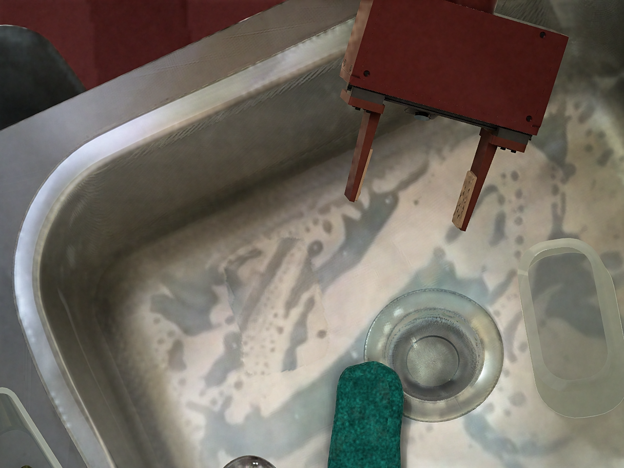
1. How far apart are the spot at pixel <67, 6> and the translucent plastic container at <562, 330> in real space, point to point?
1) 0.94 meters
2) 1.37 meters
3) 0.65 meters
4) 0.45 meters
1
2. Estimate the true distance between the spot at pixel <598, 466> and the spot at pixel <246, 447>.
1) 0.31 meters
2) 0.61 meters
1
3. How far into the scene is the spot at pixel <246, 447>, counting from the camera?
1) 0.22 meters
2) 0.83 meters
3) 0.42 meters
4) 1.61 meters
4
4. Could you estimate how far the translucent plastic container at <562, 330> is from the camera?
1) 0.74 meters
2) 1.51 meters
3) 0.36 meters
2
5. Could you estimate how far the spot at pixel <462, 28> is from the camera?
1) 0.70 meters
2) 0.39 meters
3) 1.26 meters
3
